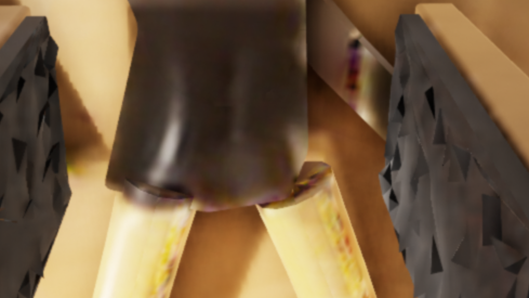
Would the point at <318, 27> remain out ahead of the end effector after it moves 1 inch forward? Return a boolean. -> False
The point at <318, 27> left of the gripper? Return a boolean. -> False
does the gripper need to shift left to line up with the point at <313, 16>
Return a boolean. -> False
